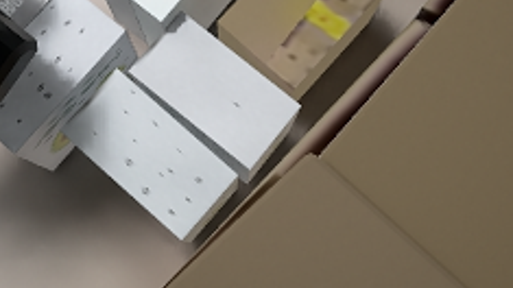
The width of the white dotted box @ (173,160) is 3 inches.
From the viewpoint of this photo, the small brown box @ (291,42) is 31 inches away.
